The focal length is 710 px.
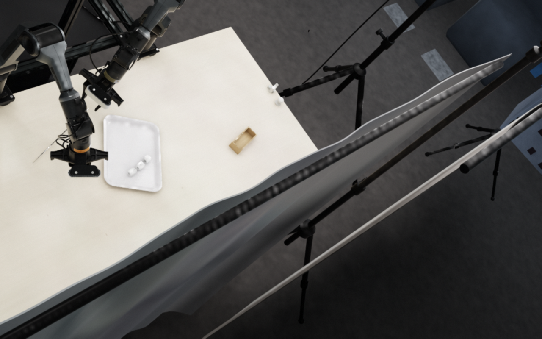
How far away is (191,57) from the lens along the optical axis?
275.2cm

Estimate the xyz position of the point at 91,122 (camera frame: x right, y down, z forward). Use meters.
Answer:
(-0.491, -0.128, 1.954)

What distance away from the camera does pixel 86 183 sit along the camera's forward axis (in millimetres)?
2262

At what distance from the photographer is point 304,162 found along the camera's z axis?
1.514m

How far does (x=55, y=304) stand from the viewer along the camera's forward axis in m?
1.125

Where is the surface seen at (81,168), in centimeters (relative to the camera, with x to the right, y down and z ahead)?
(-53.8, -0.4, 202.1)

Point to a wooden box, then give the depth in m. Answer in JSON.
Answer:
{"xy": [247, 132], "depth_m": 2.705}

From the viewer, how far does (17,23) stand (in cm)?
243.0

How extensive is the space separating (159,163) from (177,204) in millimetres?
151

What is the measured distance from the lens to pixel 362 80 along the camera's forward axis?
3630mm

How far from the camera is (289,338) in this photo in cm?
326.4

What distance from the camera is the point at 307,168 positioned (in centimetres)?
146.5

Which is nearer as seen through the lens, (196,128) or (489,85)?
(489,85)

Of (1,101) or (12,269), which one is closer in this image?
(12,269)

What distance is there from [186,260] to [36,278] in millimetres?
517

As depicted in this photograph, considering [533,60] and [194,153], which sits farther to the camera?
[194,153]

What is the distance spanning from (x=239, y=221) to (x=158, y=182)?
2.335 feet

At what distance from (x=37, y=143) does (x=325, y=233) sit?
180.5cm
